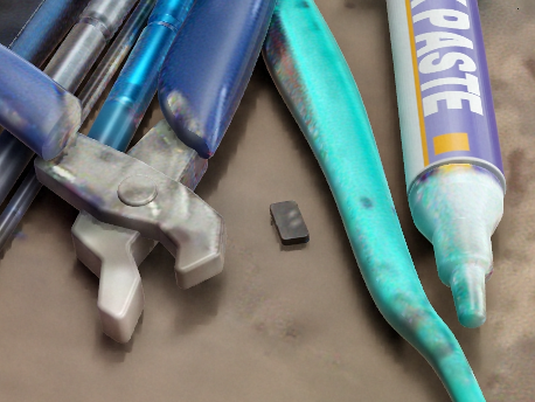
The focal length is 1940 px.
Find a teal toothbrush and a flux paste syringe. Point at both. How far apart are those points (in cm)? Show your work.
Teal toothbrush: pixel (339, 144), depth: about 37.4 cm
Flux paste syringe: pixel (425, 52), depth: about 37.6 cm
Offset across the image: about 2.5 cm
Depth offset = 37.6 - 37.4 = 0.2 cm
Total distance = sqrt(offset across the image^2 + depth offset^2) = sqrt(2.5^2 + 0.2^2) = 2.5 cm
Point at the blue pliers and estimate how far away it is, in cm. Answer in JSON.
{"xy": [137, 194], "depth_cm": 36.8}
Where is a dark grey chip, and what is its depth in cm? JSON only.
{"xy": [290, 222], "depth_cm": 37.3}
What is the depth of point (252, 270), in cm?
36.9
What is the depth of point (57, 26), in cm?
41.2
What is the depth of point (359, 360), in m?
0.352
